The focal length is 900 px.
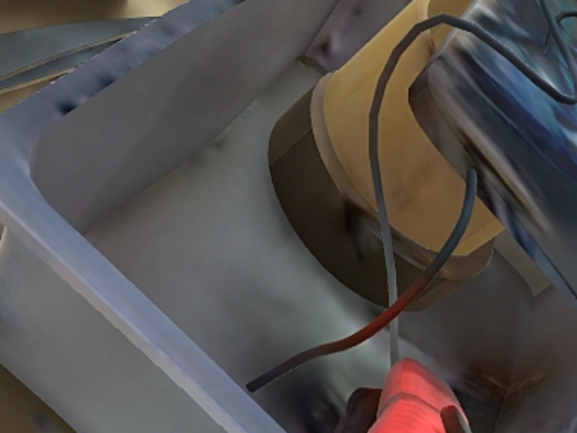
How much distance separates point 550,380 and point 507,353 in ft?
0.122

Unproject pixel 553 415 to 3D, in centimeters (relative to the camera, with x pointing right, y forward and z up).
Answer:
(8.6, 28.7, -6.5)

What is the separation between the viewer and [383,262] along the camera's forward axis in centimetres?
29.2

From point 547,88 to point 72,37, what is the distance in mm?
142

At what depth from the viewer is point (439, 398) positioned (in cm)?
23.2

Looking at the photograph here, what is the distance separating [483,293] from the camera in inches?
14.05

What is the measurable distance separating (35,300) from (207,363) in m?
0.043

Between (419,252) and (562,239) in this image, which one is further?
(419,252)

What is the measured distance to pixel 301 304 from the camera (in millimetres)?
284

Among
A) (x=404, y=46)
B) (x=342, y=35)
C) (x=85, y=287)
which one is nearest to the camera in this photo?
(x=85, y=287)

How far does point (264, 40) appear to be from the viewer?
27.6 centimetres

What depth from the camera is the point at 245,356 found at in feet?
0.843

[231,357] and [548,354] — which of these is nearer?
[231,357]

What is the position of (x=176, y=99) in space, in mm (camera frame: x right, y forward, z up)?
(-28, 238, 30)

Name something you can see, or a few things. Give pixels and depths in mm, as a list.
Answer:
- tape roll [330, 189]: 290 mm

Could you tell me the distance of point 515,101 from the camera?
270mm

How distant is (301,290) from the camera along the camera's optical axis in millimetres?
288

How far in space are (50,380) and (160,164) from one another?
0.260ft
